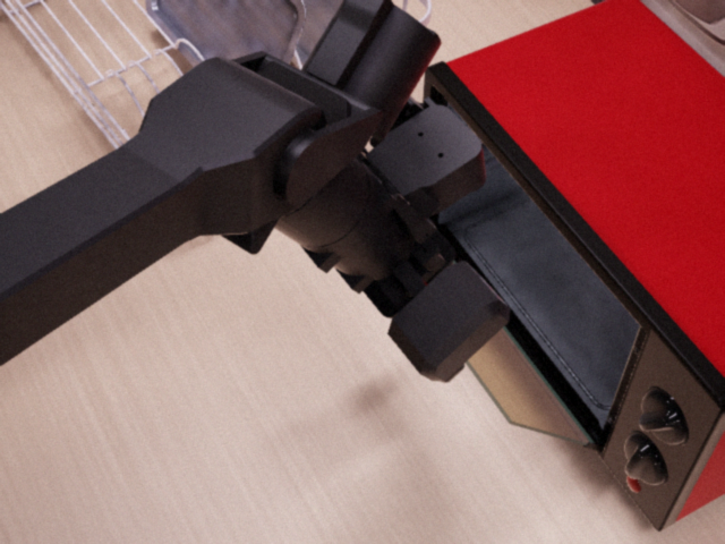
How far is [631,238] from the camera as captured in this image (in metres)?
0.689

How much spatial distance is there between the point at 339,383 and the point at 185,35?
0.401 m

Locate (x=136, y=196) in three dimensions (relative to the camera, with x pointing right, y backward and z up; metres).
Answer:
(-0.092, -0.444, 0.031)

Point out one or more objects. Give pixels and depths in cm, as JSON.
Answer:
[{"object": "white wire rack", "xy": [114, 136], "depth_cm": 94.0}]

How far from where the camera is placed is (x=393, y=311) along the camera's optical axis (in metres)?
0.662

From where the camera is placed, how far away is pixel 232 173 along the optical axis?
1.543ft

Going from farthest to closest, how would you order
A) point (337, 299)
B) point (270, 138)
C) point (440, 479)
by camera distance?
point (337, 299) > point (440, 479) > point (270, 138)

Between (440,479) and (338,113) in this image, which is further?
(440,479)

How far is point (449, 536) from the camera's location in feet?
2.537

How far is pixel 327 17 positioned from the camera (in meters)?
0.987

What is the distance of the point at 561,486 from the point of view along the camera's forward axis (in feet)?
2.610

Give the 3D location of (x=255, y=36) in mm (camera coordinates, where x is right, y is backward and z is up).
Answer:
(-95, -965, 208)

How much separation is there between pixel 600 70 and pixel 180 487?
429 mm

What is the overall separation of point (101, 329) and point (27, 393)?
0.254ft

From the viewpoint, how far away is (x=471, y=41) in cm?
108.8

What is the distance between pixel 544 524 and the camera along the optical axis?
77.8 centimetres

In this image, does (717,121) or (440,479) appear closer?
(717,121)

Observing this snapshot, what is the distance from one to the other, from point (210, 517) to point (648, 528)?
1.028 feet
